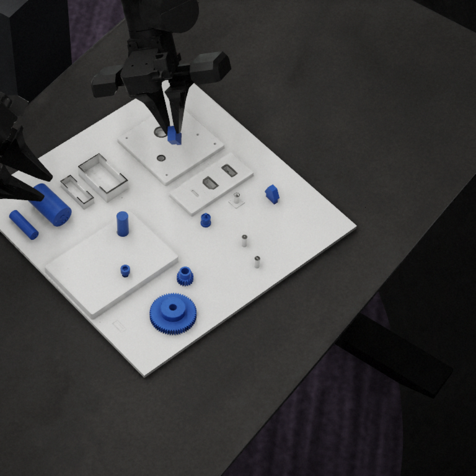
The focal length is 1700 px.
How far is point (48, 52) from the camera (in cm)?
278.0
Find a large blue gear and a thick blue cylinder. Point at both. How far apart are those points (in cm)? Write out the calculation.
Large blue gear: at (182, 312), depth ≈ 225.5 cm
Thick blue cylinder: at (56, 212), depth ≈ 233.8 cm
Difference across the image ≈ 22.1 cm
Depth difference = 233.8 − 225.5 = 8.3 cm
Straight-line distance = √(difference across the image² + depth difference²) = √(22.1² + 8.3²) = 23.6 cm
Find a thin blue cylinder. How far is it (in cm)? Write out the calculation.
Position in the image: (20, 223)
Edges: (11, 212), (36, 237)
Apparent size = √((36 − 11)² + (237 − 212)²) = 35 px
Real size ≈ 5.1 cm
Distance from the camera = focal length × real size / apparent size = 1700 × 5.1 / 35 = 247.7 cm
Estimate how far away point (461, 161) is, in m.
2.466
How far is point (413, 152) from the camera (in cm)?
247.4
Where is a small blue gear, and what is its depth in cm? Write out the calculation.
Position in the image: (185, 276)
Edges: (185, 266), (185, 286)
Apparent size = 286 − 266 = 20 px
Real size ≈ 2.8 cm
Distance from the camera = focal length × real size / apparent size = 1700 × 2.8 / 20 = 238.0 cm
